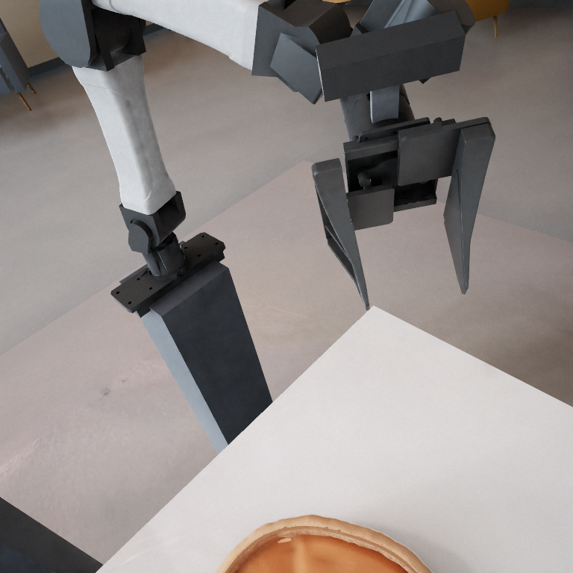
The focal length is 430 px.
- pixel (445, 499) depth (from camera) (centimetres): 42
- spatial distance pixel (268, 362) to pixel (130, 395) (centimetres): 50
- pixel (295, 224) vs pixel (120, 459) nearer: pixel (120, 459)
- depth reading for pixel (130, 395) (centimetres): 152
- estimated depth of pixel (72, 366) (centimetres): 167
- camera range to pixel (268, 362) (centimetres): 153
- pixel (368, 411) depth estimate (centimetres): 50
